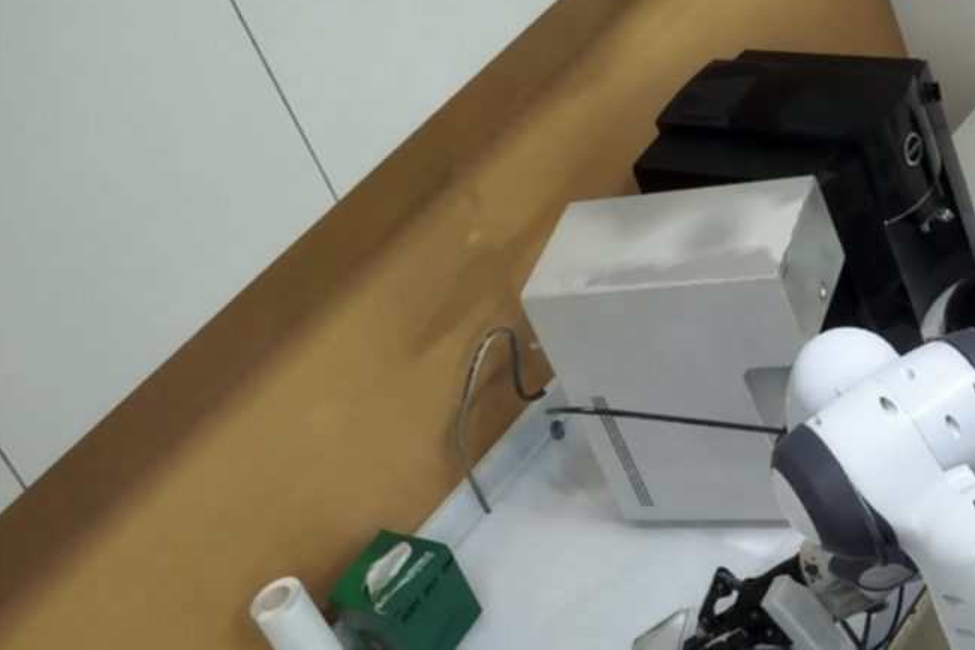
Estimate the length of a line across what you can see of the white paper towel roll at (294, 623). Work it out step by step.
True size ≈ 6.3 cm
Edges: (269, 640), (317, 609)
Size in the image = sqrt((317 - 269)^2 + (640 - 609)^2) = 57 px
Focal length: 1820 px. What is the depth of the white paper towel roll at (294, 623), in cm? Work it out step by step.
Depth = focal length * true size / size in the image = 1820 * 6.3 / 57 = 201.2 cm
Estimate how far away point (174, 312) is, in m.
1.680
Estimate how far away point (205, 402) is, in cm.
209.8
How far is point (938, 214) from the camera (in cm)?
230.3
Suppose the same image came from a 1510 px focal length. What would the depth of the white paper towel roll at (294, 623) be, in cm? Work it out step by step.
Depth = focal length * true size / size in the image = 1510 * 6.3 / 57 = 166.9 cm
